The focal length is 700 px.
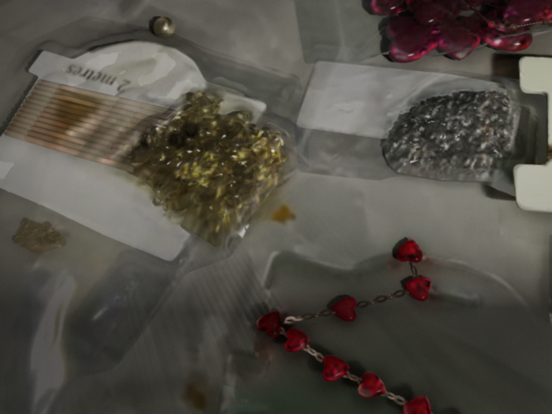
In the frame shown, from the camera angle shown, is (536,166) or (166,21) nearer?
(536,166)

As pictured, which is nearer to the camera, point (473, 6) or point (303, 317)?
point (303, 317)

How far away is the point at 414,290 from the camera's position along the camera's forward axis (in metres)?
0.179

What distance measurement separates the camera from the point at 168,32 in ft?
0.804

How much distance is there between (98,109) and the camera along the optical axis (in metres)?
0.226

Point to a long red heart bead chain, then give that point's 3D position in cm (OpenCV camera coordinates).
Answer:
(373, 389), at (2.3, 4.2, 16.2)

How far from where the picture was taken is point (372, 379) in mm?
163

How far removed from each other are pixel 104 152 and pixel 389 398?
0.374ft

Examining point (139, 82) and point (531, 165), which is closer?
point (531, 165)

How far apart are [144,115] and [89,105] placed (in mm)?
20

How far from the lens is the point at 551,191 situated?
0.175 metres

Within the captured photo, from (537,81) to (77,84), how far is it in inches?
5.78

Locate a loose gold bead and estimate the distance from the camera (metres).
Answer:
(160, 25), 0.244 metres

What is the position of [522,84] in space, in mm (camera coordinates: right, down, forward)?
(69, -34, 194)

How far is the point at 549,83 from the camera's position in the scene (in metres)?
0.193

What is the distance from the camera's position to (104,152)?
0.216 meters

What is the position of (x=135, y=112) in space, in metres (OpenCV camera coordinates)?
(-0.045, -0.030, 0.223)

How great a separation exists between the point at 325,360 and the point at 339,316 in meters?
0.015

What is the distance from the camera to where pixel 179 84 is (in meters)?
0.230
